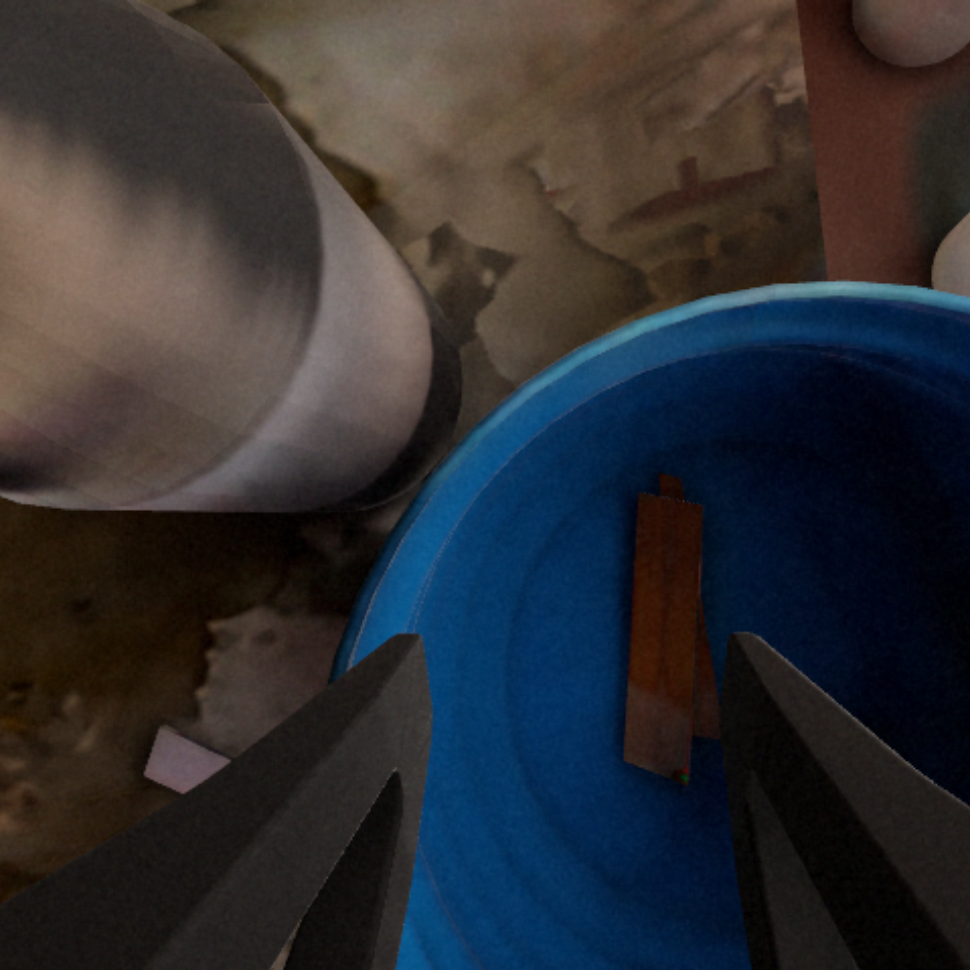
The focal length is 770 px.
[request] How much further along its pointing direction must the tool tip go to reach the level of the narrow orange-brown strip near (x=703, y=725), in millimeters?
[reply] 118 mm
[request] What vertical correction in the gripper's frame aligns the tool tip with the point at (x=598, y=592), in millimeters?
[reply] down 98 mm
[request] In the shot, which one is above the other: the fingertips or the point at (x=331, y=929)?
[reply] the fingertips
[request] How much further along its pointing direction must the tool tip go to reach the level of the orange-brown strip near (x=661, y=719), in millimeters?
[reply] 118 mm
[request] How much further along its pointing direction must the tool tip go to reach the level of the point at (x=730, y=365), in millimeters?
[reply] 149 mm
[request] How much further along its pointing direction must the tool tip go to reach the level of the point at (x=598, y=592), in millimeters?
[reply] 148 mm
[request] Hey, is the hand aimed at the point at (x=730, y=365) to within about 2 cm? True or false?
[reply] false
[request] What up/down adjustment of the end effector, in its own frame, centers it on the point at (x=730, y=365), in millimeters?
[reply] down 16 mm
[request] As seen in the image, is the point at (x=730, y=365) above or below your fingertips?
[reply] above
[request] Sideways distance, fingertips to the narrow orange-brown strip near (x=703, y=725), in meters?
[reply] right 0.040 m
